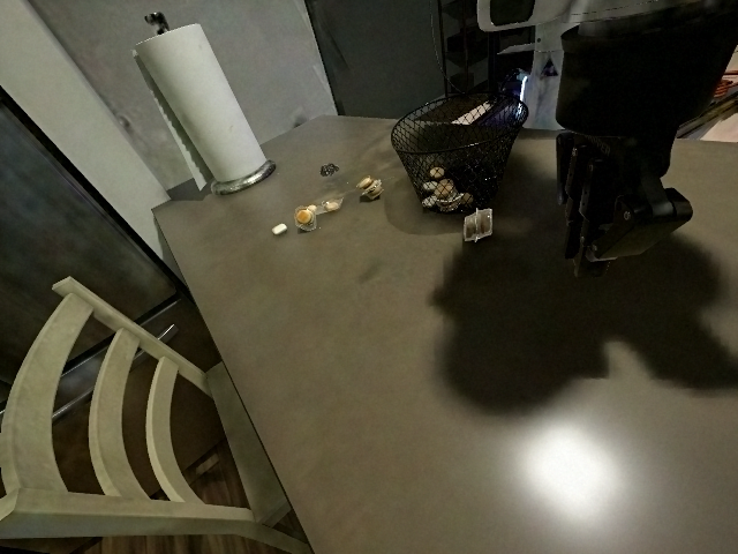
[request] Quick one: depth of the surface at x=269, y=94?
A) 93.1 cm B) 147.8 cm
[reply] B)
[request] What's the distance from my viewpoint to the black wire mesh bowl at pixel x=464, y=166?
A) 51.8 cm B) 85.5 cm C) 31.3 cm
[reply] A)
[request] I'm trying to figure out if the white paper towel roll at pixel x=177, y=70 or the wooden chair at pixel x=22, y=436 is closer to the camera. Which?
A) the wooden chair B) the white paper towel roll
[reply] A)
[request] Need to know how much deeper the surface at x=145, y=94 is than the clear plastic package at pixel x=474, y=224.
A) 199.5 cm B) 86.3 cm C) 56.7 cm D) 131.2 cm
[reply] B)
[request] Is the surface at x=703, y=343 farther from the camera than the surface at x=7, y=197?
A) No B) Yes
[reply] A)
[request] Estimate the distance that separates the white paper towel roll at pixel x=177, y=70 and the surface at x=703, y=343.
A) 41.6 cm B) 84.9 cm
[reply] B)
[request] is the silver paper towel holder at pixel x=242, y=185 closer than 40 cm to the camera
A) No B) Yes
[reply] A)
